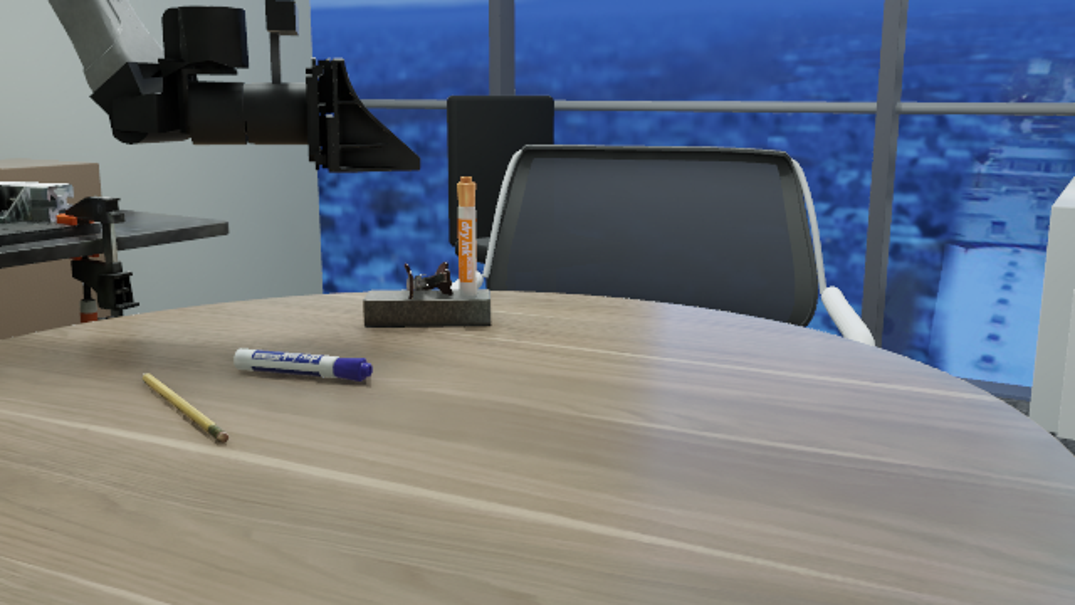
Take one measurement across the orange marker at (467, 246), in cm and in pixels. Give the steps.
Physical size ≈ 8.9 cm
Endpoints: (467, 207), (467, 295)
Size in pixels = 295 - 207 = 88 px
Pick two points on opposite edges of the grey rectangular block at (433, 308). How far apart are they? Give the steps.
Physical size ≈ 12.6 cm
Endpoints: (362, 308), (490, 308)
Size in pixels = 490 - 362 = 128 px
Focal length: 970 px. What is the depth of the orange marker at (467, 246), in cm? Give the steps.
Depth = focal length · physical size / size in pixels = 970 · 8.9 / 88 = 98.1 cm
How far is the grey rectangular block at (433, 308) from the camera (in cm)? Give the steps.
Depth = focal length · physical size / size in pixels = 970 · 12.6 / 128 = 95.5 cm
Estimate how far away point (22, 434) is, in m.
0.660
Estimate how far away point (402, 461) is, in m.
0.613
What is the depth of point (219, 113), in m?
0.865
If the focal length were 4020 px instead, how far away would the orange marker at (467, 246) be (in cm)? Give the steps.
Depth = focal length · physical size / size in pixels = 4020 · 8.9 / 88 = 406.6 cm
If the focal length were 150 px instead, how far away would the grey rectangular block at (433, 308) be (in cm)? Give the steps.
Depth = focal length · physical size / size in pixels = 150 · 12.6 / 128 = 14.8 cm
